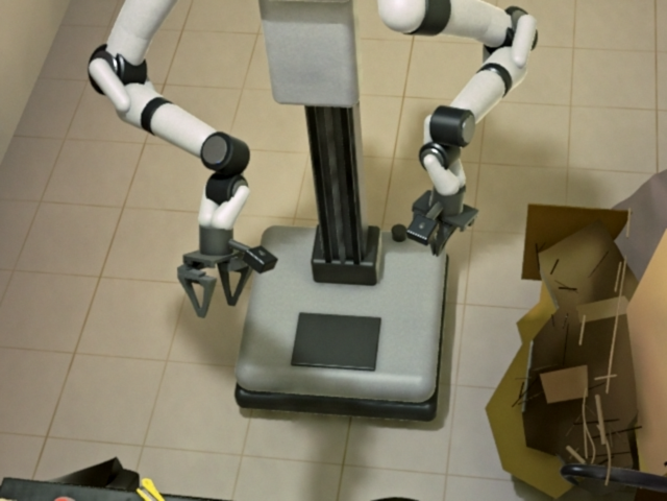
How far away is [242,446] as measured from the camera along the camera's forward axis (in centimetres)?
292.9

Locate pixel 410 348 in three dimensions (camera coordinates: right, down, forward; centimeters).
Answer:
(17.9, 22.8, 283.9)

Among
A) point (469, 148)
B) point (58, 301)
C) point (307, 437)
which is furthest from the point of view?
point (469, 148)

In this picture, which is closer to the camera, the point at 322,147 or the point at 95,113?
the point at 322,147

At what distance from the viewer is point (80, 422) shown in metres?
3.001

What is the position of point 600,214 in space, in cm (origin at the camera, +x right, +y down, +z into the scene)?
(64.5, -8.7, 292.6)

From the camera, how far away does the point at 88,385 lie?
3.065 metres

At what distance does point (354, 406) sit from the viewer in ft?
9.392

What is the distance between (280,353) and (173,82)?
3.962 feet

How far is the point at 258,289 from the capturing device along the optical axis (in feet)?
9.760

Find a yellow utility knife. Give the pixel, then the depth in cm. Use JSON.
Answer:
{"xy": [141, 491], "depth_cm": 204.7}

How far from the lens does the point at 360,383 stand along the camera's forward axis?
2.804 m

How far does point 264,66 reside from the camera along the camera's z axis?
374.0cm

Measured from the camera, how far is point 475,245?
3.256 metres

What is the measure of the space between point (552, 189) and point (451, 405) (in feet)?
2.456

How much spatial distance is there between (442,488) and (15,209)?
147.8cm

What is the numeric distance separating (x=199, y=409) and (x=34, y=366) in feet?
1.505

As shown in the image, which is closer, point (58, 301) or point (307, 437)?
point (307, 437)
